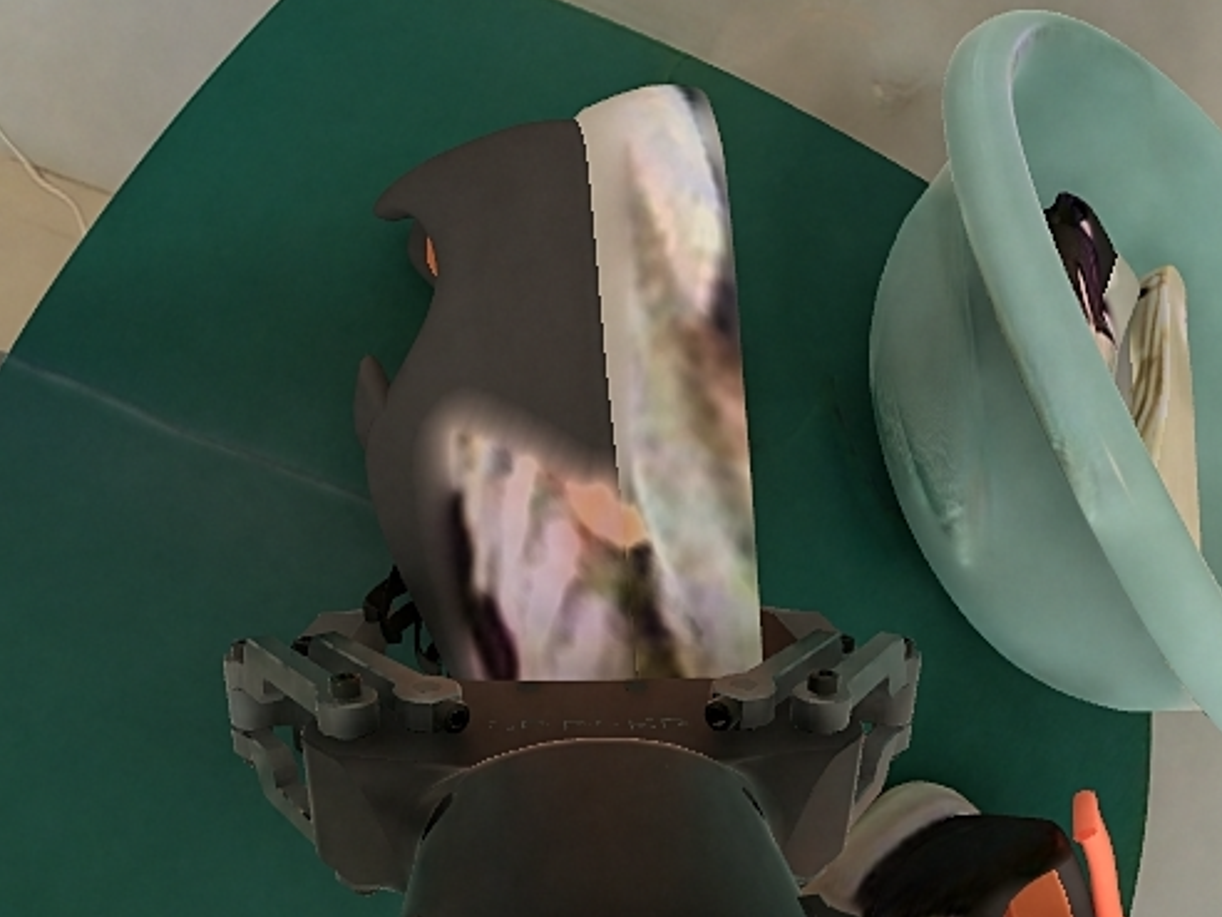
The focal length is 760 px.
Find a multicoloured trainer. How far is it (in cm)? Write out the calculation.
Location: (602, 406)
Edge pixels: (353, 400), (742, 378)
Size in pixels = √((742 − 353)² + (400 − 378)²) = 390 px
Physical size ≈ 10.1 cm
Distance from the camera = focal length × physical size ÷ size in pixels = 760 × 10.1 ÷ 390 = 19.7 cm
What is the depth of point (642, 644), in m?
0.167
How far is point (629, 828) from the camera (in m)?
0.067
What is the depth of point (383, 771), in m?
0.102
